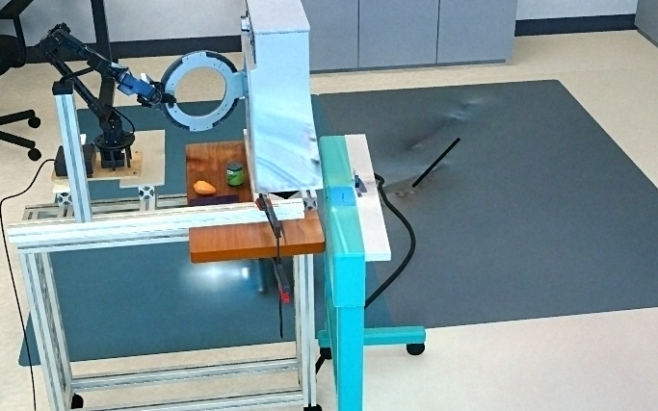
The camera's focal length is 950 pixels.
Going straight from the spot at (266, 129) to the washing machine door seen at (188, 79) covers 33 cm.
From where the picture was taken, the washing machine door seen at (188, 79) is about 253 cm away.
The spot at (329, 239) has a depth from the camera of 227 cm.
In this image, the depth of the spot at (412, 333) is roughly 302 cm.
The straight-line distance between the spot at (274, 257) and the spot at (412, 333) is 87 cm.
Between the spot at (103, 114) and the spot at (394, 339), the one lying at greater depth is the spot at (394, 339).
